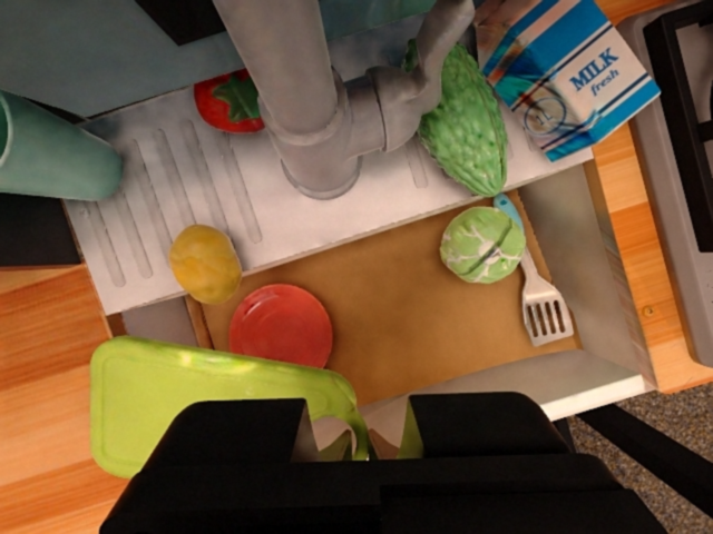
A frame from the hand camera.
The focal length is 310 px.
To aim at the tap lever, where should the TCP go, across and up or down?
0.018 metres to the right, 0.139 metres up

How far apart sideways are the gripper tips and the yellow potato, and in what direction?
0.084 metres to the left

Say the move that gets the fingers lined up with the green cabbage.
0.101 metres to the right, 0.060 metres up

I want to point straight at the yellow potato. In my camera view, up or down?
Up

